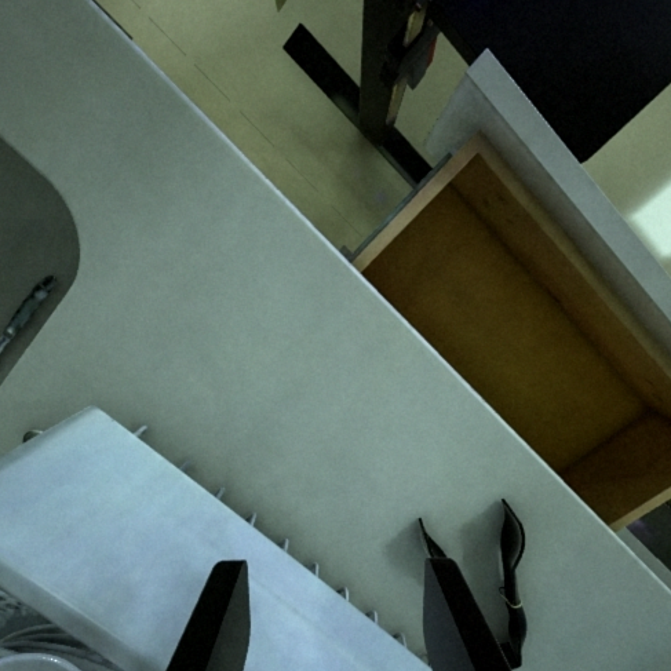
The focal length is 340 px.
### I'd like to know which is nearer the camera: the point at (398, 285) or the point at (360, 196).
point at (398, 285)

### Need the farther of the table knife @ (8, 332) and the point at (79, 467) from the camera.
table knife @ (8, 332)

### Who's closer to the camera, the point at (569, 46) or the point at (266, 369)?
point at (266, 369)

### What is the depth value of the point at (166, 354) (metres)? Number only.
0.252

